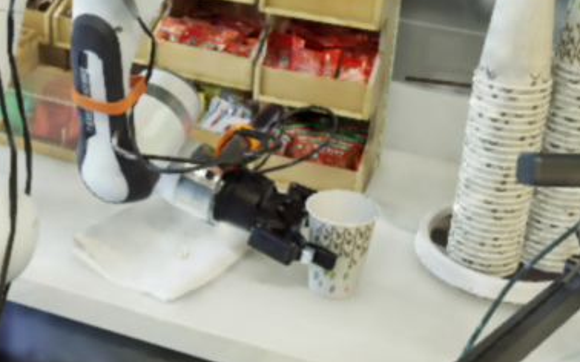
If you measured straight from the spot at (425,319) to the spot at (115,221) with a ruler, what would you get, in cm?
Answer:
42
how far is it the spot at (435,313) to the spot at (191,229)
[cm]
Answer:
34
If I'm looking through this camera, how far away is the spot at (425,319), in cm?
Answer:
141
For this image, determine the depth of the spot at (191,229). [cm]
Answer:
155
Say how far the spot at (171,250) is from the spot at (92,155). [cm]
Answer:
23
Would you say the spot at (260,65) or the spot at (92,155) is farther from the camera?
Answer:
spot at (260,65)
